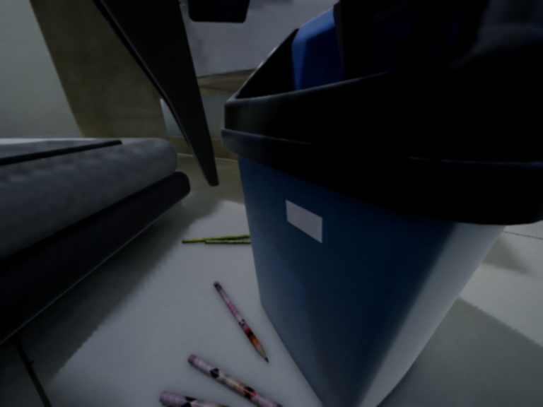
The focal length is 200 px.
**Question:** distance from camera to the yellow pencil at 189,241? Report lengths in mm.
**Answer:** 409 millimetres.

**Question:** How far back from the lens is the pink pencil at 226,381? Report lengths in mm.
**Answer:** 191 millimetres.

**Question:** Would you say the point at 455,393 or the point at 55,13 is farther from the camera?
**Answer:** The point at 55,13.

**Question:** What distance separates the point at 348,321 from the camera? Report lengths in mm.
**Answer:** 112 millimetres.

